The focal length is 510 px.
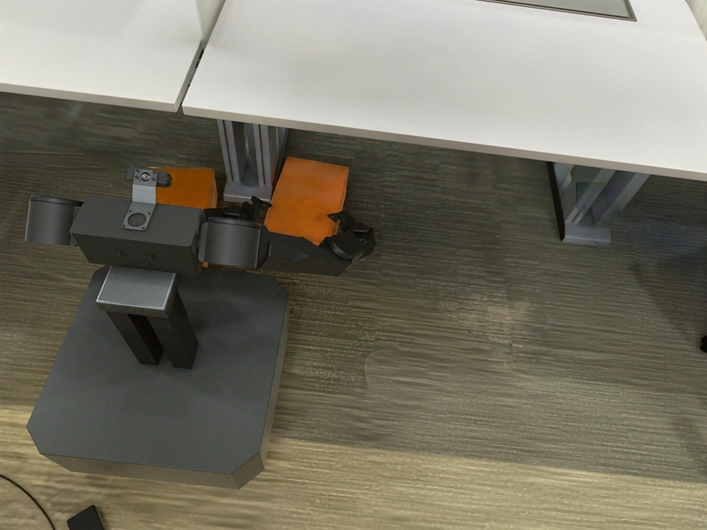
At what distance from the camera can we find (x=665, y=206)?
231.9 centimetres

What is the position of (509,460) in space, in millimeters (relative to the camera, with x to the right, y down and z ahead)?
(498, 625, 1627)

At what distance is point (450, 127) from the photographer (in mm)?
1193

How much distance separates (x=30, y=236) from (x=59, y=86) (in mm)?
342

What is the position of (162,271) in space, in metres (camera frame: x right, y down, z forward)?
(-0.445, 0.016, 1.189)

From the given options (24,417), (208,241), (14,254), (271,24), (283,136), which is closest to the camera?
(208,241)

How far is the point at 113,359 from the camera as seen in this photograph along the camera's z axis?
4.703 ft

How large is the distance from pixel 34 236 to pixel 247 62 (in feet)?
2.079

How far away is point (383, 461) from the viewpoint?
1.591 meters

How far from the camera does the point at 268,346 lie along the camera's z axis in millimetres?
1495

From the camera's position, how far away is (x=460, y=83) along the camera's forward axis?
1288 millimetres

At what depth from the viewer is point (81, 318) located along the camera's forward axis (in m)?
1.493

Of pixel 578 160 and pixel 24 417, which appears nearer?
pixel 578 160

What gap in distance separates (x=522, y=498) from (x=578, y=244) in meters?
1.085

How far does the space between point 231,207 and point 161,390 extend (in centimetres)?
65.0

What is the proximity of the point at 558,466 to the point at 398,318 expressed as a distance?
2.321 feet

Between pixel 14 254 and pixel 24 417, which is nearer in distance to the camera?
pixel 24 417

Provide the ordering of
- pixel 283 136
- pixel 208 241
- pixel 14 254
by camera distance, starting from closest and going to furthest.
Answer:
pixel 208 241
pixel 14 254
pixel 283 136

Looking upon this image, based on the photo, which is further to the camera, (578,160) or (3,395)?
(3,395)

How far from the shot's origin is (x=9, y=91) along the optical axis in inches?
45.20

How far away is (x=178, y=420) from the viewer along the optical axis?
1.356 metres

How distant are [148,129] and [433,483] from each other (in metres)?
1.890

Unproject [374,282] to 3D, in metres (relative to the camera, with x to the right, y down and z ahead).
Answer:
(0.082, 0.067, 1.957)
